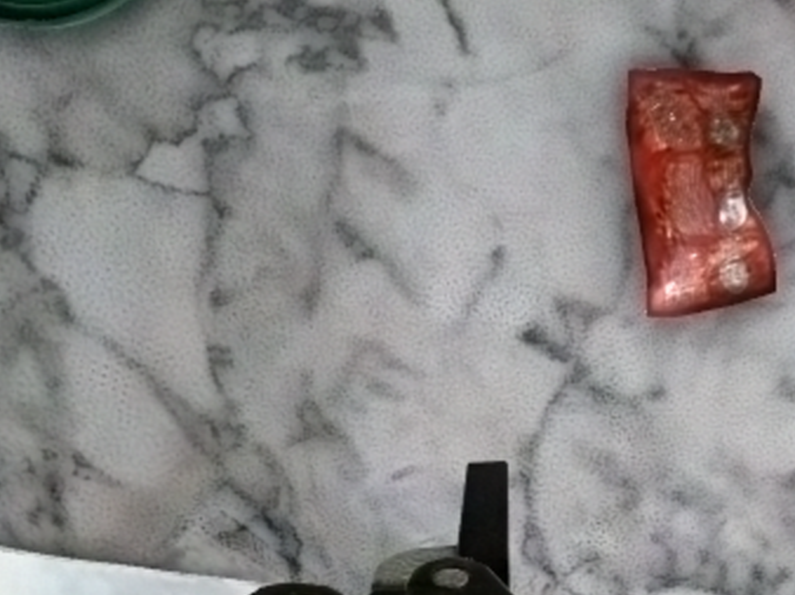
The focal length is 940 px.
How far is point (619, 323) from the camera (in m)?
0.269
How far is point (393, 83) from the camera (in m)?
0.251
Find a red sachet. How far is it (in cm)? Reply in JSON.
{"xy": [709, 255], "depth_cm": 25.3}
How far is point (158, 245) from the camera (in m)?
0.264
